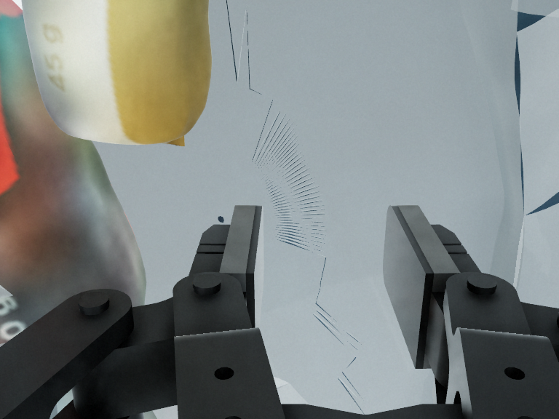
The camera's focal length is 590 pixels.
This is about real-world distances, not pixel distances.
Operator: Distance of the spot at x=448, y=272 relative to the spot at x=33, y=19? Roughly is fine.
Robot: 10 centimeters
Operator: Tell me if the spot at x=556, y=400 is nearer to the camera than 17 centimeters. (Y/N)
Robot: Y
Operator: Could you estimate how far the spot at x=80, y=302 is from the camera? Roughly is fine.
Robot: 10 centimeters
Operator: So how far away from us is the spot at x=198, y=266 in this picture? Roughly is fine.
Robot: 12 centimeters
